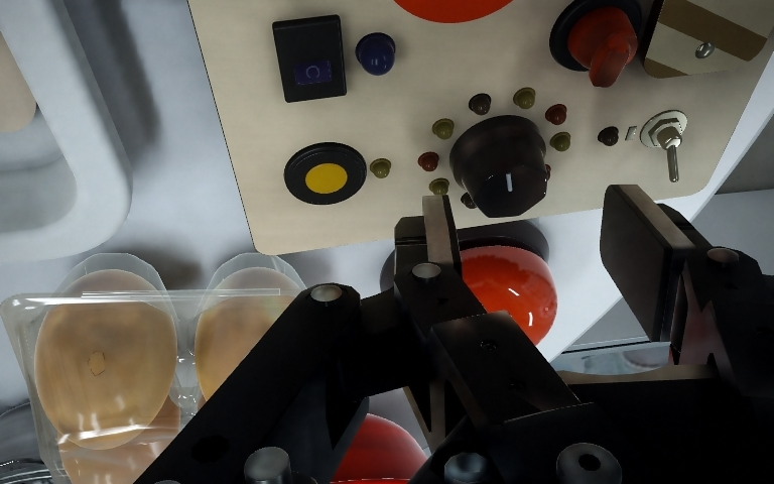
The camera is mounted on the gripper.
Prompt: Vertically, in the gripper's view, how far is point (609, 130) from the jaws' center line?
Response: Approximately 1.4 centimeters up.

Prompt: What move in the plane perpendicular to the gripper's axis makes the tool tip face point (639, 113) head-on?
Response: Move 3.8 centimeters right and 1.9 centimeters up to align with point (639, 113).

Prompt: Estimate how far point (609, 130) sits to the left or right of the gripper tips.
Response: 3.0 centimeters right, more or less.

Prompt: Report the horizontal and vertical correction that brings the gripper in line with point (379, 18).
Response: The offset is 3.6 centimeters left and 4.9 centimeters up.

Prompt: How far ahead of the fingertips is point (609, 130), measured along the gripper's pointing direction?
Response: 3.4 centimeters from the fingertips.

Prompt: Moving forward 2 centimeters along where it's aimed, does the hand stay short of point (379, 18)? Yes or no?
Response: no

